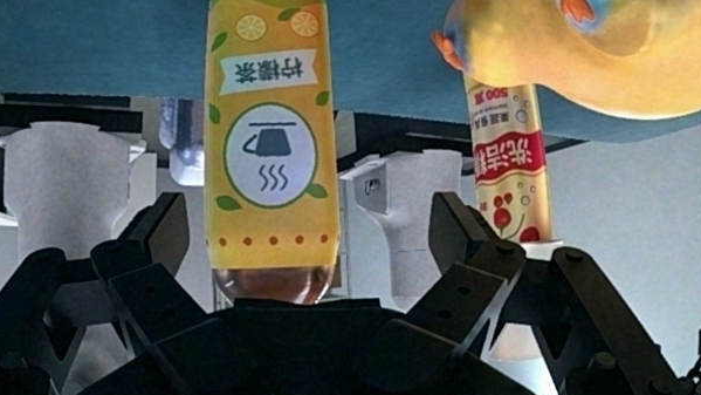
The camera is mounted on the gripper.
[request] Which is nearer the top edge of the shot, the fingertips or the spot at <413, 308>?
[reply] The fingertips.
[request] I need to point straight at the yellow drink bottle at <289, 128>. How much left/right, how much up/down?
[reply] Left: 8 millimeters; up: 19 millimeters.
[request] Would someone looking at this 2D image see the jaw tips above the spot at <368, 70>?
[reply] No.
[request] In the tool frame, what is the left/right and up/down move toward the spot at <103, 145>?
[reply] Left: 220 millimeters; down: 57 millimeters.
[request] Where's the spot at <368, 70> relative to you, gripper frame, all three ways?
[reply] Right: 50 millimeters; up: 20 millimeters; forward: 236 millimeters.
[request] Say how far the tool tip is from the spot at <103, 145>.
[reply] 355 millimeters.
